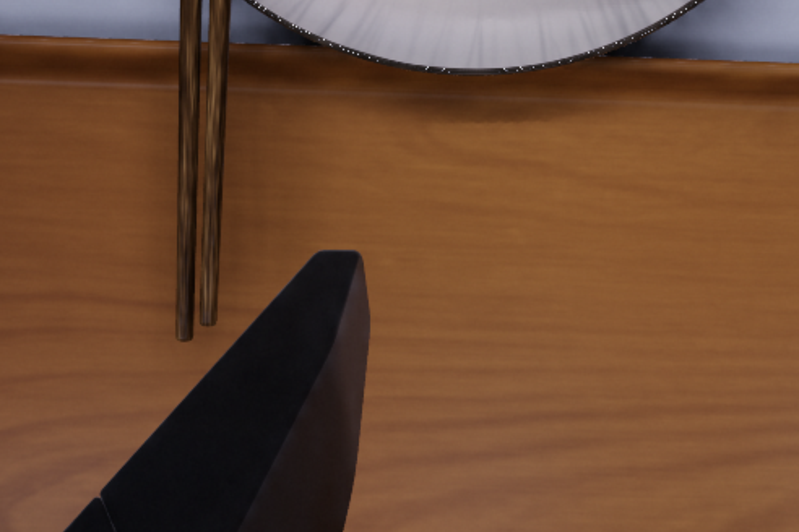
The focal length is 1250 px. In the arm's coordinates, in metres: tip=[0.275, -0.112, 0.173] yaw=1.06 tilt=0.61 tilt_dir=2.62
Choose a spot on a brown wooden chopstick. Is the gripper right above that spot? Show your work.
Brown wooden chopstick: at (190, 51)
Spot straight below the gripper: (580, 170)
Offset right in the image ≈ -0.088 m
Offset up in the image ≈ 0.029 m
Image right, in the arm's axes = (cos(yaw), sin(yaw)) = (cos(1.06), sin(1.06)) = (0.489, 0.872)
Image up, in the arm's axes = (-sin(yaw), cos(yaw)) = (-0.872, 0.489)
Move = offset right · image right + offset up · image up = -0.088 · (0.489, 0.872) + 0.029 · (-0.872, 0.489) = (-0.068, -0.063) m
Goal = tip + move = (0.275, -0.112) + (-0.068, -0.063) = (0.207, -0.175) m
Distance to move = √((-0.068)² + (-0.063)²) = 0.093 m
Lined up (within 0.02 m)? 0.093 ≥ 0.02, so no
